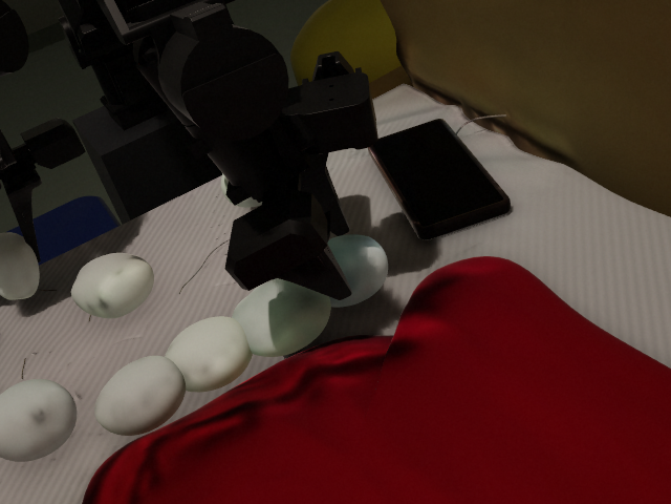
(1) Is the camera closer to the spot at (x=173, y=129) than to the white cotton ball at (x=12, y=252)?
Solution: no
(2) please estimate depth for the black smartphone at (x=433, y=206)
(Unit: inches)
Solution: 25.2 in.
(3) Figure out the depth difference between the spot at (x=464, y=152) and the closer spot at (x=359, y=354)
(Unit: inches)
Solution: The spot at (x=464, y=152) is 7.6 in farther back.
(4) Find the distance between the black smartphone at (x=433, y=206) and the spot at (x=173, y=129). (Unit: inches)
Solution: Roughly 16.1 in in a straight line.
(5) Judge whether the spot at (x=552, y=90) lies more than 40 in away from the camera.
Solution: no
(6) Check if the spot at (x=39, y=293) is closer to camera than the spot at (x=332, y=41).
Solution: yes
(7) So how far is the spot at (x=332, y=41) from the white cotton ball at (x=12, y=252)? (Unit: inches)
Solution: Just about 52.2 in.
